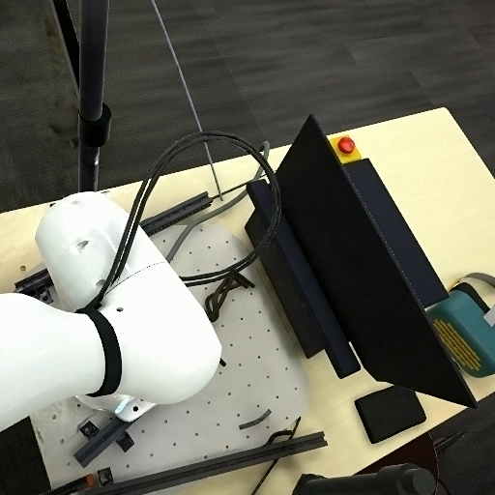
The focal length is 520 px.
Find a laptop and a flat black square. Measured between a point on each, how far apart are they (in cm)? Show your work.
Laptop: pixel (367, 235), depth ≈ 74.9 cm
Flat black square: pixel (374, 412), depth ≈ 97.3 cm
Gap in the image plane ≈ 33.1 cm
Depth gap = 97.3 − 74.9 = 22.4 cm
Distance = √(gap in the image plane² + depth gap²) = √(33.1² + 22.4²) = 40.0 cm
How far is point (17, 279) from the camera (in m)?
0.912
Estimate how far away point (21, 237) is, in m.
0.946
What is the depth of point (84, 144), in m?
0.763
